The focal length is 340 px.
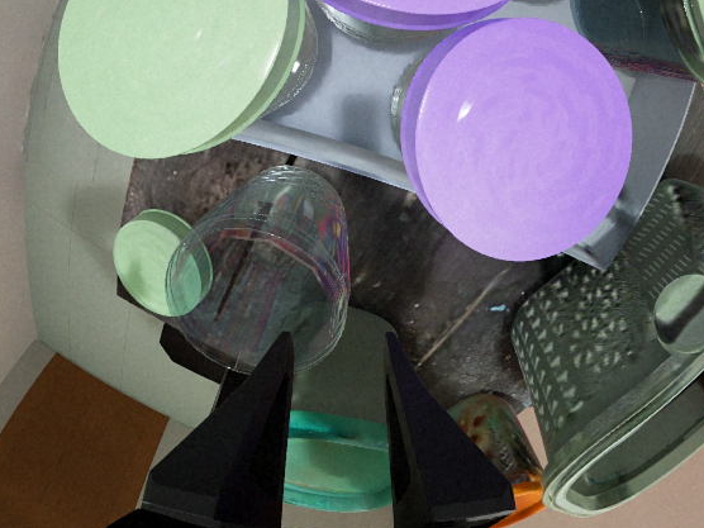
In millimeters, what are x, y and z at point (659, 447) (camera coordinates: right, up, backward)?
(306, -181, -202)

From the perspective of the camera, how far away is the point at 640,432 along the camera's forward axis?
229 millimetres

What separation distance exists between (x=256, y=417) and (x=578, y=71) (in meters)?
0.150

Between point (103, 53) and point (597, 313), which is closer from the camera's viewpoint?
point (103, 53)

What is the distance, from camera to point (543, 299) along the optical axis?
0.256 m

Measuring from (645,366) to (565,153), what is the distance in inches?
5.58

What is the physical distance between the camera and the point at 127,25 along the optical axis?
7.5 cm

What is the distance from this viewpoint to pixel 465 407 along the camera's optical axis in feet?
1.094

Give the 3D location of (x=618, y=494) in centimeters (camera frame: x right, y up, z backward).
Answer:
(25.6, -22.0, -19.9)

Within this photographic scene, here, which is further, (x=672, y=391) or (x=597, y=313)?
(x=597, y=313)

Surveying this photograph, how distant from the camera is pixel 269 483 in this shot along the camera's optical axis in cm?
9.9

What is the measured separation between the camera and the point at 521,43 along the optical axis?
0.084m

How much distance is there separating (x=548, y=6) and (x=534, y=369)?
0.268 metres

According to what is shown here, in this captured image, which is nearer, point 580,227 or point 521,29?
point 521,29

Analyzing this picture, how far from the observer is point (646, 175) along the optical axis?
16.7 cm

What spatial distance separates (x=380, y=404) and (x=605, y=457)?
0.273 metres

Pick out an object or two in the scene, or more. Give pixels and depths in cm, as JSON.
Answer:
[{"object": "jar", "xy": [224, 299], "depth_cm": 20.7}, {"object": "purple lid", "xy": [491, 166], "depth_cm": 10.6}]

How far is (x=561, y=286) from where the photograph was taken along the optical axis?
24.7cm
